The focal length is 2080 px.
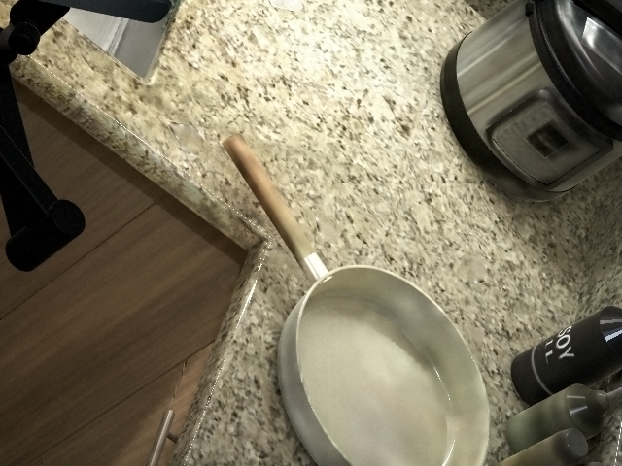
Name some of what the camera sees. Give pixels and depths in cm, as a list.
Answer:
- pressure cooker (492, 110): 264.0 cm
- white pan (360, 343): 239.1 cm

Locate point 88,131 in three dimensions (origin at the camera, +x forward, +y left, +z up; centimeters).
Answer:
(231.1, 24.6, 11.3)

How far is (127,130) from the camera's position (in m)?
2.307

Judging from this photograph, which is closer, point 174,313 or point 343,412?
point 343,412

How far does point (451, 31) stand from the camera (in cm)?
279.2

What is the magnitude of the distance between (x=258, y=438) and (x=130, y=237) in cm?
35.9

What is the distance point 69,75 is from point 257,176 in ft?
0.777

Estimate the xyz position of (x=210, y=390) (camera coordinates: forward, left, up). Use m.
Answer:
(2.217, 0.107, -0.168)

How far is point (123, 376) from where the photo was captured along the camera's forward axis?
101.02 inches

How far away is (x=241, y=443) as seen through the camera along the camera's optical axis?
220.8 centimetres

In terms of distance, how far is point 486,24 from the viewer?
2.695 meters

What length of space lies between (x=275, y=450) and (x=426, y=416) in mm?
244

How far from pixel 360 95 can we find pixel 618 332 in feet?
1.460

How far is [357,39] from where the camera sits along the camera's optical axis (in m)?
2.650

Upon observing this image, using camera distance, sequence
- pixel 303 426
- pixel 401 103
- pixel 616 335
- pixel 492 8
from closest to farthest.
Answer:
pixel 303 426 → pixel 616 335 → pixel 401 103 → pixel 492 8

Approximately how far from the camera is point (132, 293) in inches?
100.02

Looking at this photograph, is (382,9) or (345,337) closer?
(345,337)

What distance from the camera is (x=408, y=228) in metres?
2.549
